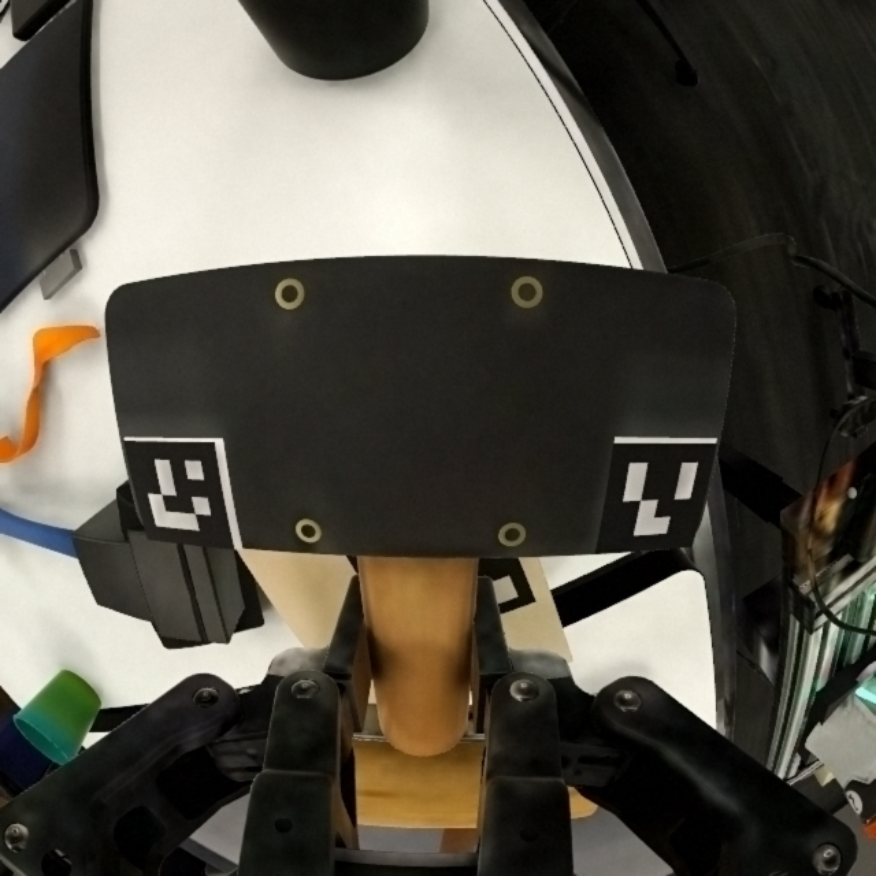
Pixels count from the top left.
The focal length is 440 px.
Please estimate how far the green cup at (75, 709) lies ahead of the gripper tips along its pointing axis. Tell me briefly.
About 5.9 centimeters along the axis.
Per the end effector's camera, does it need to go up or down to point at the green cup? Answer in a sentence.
Camera frame says down.
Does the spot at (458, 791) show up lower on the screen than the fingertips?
Yes.
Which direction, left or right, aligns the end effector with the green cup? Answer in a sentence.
That's left.
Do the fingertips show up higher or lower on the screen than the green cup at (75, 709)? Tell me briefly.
In the photo, the fingertips appear higher than the green cup at (75, 709).
